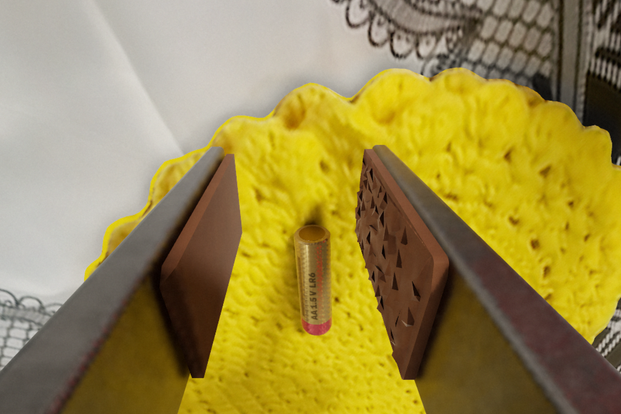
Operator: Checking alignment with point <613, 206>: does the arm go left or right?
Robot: Easy: right.
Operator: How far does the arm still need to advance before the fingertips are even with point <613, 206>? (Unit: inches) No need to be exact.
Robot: 2 in forward.
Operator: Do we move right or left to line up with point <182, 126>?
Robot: Left, as far as I can tell.
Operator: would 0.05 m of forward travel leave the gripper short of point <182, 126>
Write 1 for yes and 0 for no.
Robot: 0
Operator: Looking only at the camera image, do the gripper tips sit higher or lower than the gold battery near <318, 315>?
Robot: The gripper tips are higher in the camera image.
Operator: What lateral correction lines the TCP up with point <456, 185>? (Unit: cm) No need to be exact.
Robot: Just about 7 cm to the right.
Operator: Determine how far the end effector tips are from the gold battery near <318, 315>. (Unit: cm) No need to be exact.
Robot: roughly 6 cm
